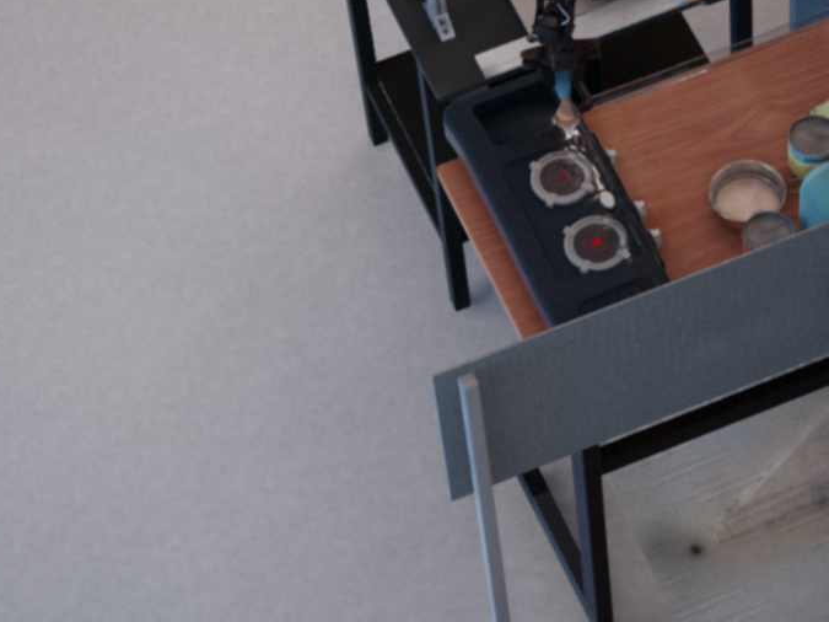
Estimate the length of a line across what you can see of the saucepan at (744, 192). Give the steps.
True size ≈ 9.9 cm
Opposite edges: (713, 208), (780, 174)
Apparent size = √((780 − 713)² + (208 − 174)²) = 75 px
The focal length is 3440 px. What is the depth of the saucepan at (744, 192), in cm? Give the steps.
Depth = focal length × true size ÷ apparent size = 3440 × 9.9 ÷ 75 = 454.1 cm
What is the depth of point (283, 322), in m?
5.159
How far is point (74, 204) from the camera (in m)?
5.324
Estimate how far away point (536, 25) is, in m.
4.300
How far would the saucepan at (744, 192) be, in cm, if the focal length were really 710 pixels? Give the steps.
Depth = focal length × true size ÷ apparent size = 710 × 9.9 ÷ 75 = 93.7 cm
